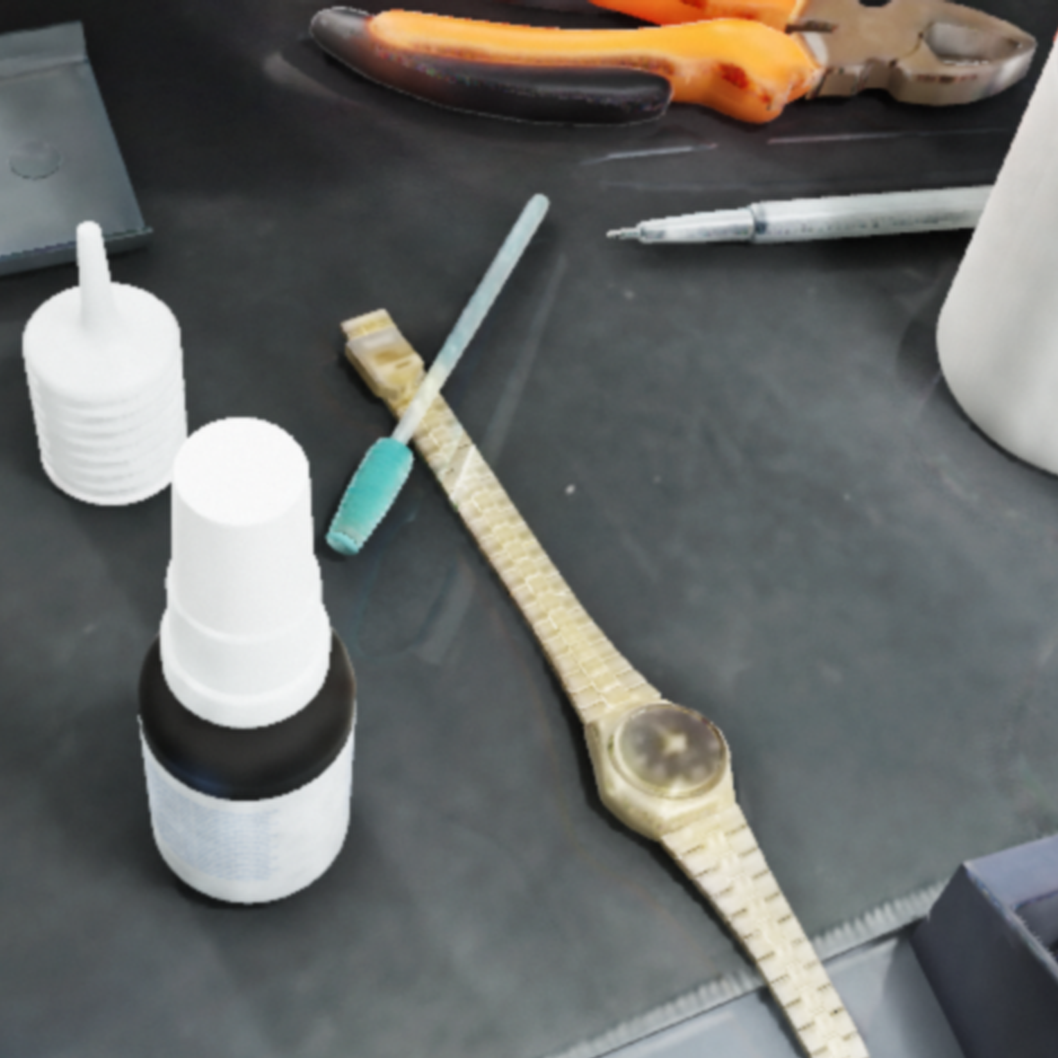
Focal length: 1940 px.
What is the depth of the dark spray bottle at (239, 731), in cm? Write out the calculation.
Physical size ≈ 3.3 cm
Edges: (142, 736), (353, 726)
Size in pixels = √((353 − 142)² + (736 − 726)²) = 211 px
Depth = focal length × physical size ÷ size in pixels = 1940 × 3.3 ÷ 211 = 30.3 cm
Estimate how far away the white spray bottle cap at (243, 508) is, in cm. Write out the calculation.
Physical size ≈ 3.1 cm
Edges: (243, 417), (243, 635)
Size in pixels = 635 − 417 = 218 px
Depth = focal length × physical size ÷ size in pixels = 1940 × 3.1 ÷ 218 = 27.6 cm
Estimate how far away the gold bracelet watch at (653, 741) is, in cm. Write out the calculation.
Physical size ≈ 2.2 cm
Edges: (598, 785), (694, 710)
Size in pixels = √((694 − 598)² + (785 − 710)²) = 122 px
Depth = focal length × physical size ÷ size in pixels = 1940 × 2.2 ÷ 122 = 35.0 cm
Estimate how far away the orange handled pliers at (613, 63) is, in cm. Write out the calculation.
Physical size ≈ 15.8 cm
Edges: (345, 63), (1028, 63)
Size in pixels = 1028 − 345 = 683 px
Depth = focal length × physical size ÷ size in pixels = 1940 × 15.8 ÷ 683 = 44.9 cm
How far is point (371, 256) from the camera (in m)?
0.42
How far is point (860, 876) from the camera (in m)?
0.34
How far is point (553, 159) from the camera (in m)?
0.44
